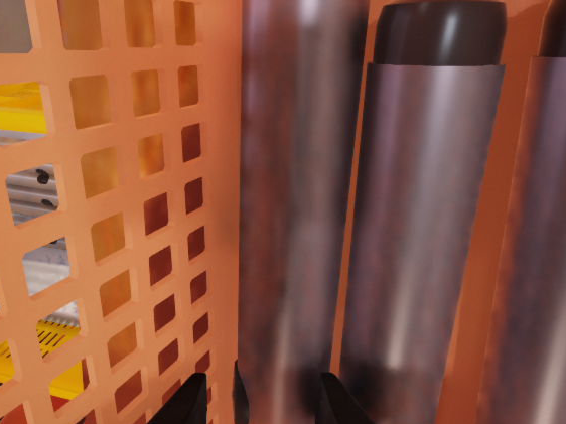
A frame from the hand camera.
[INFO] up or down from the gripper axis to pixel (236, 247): up
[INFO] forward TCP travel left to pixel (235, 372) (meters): 0.005
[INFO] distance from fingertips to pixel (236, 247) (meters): 0.035
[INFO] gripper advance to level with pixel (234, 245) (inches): 0.7
